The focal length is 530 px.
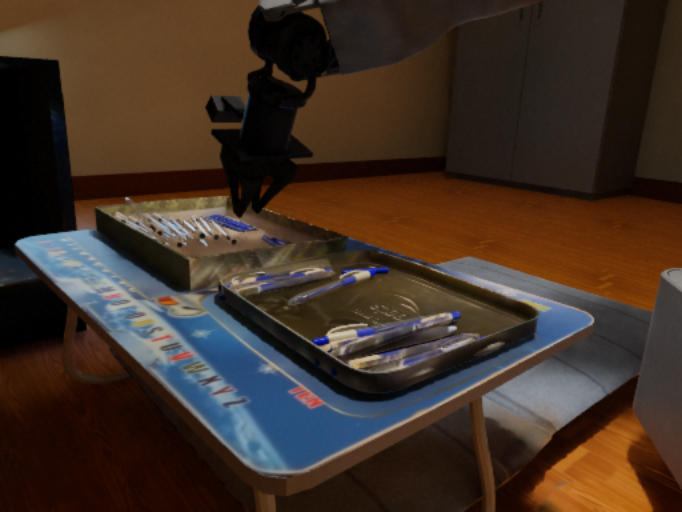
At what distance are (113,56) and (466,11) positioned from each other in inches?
76.98

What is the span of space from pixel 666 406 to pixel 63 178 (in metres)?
0.92

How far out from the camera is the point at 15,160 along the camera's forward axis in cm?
102.7

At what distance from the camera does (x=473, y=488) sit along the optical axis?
553 millimetres

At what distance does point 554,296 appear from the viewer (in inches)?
41.53

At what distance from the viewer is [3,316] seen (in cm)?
86.7

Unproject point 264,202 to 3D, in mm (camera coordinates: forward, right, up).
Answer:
(665, -96, 68)

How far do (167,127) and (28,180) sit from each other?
4.350ft

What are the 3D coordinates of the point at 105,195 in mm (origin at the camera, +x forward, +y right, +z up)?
(2195, -975, 251)

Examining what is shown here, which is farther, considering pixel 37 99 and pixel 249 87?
pixel 37 99

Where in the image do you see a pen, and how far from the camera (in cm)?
(304,272), 58.4 cm

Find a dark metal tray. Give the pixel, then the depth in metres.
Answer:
[477, 304], 0.536 metres

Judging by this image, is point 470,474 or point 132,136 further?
point 132,136

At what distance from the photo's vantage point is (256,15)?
1.776 feet

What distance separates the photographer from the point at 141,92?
86.67 inches

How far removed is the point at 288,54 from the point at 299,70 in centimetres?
1.8

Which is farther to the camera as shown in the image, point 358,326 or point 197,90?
point 197,90

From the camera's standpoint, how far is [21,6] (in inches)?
73.68

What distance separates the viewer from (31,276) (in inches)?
35.34
